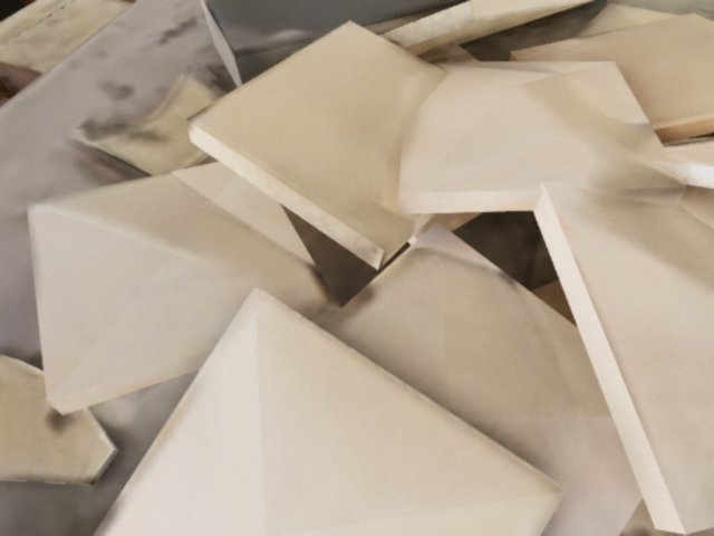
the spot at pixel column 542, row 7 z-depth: 5.7 inches.
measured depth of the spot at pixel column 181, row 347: 4.4 inches.
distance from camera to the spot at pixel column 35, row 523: 4.6 inches.
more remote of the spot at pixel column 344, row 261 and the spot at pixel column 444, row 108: The spot at pixel column 344, row 261.
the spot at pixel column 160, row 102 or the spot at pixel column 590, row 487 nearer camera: The spot at pixel column 590, row 487.
